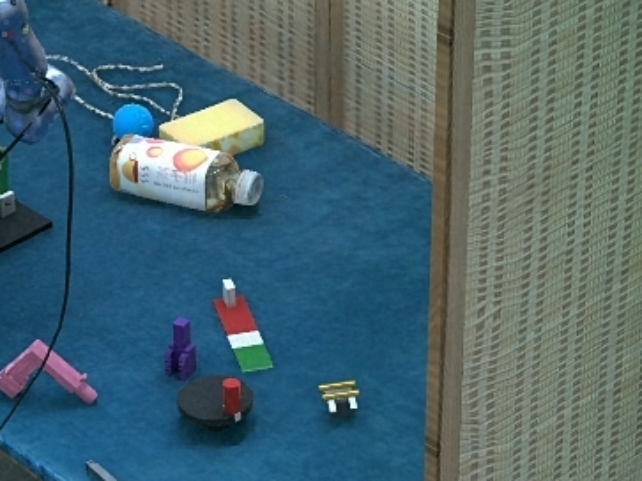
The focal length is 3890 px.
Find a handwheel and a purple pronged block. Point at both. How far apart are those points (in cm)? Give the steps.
Handwheel: pixel (204, 398), depth ≈ 424.1 cm
Purple pronged block: pixel (186, 361), depth ≈ 432.2 cm
Gap across the image ≈ 4.3 cm
Depth gap = 432.2 - 424.1 = 8.1 cm
Distance = sqrt(gap across the image^2 + depth gap^2) = sqrt(4.3^2 + 8.1^2) = 9.2 cm
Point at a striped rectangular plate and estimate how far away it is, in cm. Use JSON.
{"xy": [246, 338], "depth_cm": 438.7}
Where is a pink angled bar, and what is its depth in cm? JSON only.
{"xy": [20, 372], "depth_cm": 430.7}
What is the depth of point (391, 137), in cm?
512.4
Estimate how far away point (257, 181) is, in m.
4.585
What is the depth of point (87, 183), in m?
4.690
